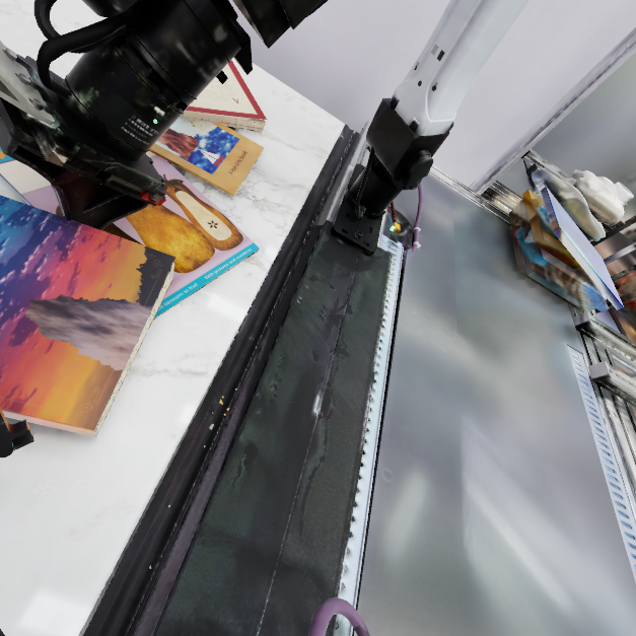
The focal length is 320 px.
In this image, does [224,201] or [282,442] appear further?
[224,201]

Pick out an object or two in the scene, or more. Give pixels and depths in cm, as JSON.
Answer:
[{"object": "tan book", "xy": [230, 160], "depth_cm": 41.8}]

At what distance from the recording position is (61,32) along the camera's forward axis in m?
0.396

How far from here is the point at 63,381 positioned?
206 mm

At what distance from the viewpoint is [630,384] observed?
0.567 metres

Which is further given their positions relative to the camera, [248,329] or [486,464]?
[486,464]

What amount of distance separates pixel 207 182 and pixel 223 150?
7.2 cm

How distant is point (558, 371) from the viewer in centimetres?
53.1

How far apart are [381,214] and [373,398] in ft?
0.931

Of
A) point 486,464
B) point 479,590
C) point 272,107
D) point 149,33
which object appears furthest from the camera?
point 272,107

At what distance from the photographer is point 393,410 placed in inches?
13.72

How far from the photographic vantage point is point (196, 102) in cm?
42.5

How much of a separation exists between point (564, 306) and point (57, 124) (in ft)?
2.595

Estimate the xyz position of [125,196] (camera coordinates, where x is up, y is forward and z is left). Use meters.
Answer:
(0.103, 0.260, 0.164)

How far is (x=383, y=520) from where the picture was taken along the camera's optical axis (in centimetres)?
28.7

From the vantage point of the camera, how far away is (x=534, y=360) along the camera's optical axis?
1.691 feet

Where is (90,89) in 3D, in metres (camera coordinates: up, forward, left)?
(0.133, 0.176, 0.133)

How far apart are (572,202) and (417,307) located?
0.789 meters
